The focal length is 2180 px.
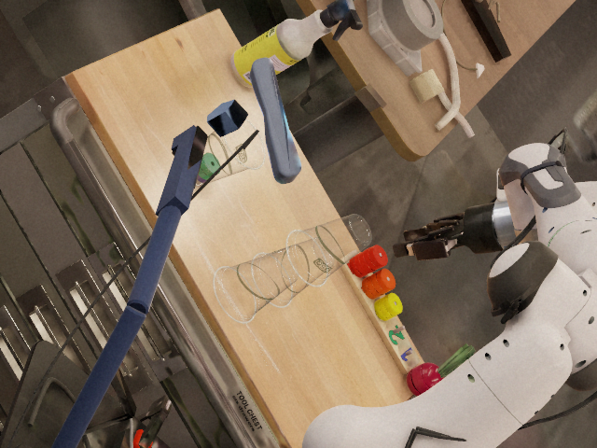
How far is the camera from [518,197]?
320.8 cm

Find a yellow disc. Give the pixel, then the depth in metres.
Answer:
(393, 307), 3.532 metres

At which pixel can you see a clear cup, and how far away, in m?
[327, 239], 3.214 m

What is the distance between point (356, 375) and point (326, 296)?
137 millimetres

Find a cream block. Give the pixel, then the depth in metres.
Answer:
(424,85), 4.329 metres

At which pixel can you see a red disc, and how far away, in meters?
(381, 260), 3.526 meters

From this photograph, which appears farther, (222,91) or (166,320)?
(222,91)

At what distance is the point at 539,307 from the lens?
9.221 feet

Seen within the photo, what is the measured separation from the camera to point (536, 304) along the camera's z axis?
281.0cm

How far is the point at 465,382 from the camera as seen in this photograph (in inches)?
109.04

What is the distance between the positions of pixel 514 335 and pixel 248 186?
30.63 inches

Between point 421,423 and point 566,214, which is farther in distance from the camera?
point 566,214

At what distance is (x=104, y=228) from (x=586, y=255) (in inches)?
30.07

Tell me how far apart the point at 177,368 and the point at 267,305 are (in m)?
0.179

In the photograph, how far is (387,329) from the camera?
11.649ft

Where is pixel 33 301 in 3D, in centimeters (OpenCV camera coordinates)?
(-40.9, 11.9, 335.5)

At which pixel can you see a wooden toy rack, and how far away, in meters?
(409, 360), 3.563 meters

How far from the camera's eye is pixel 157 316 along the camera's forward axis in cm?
325.5

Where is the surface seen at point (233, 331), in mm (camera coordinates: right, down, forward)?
(-97, 161, 3248)

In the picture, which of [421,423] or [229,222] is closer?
[421,423]

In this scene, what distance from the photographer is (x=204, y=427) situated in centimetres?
327.9

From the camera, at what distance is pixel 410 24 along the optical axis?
426.2 centimetres

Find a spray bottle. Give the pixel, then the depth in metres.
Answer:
(286, 47), 3.477 metres
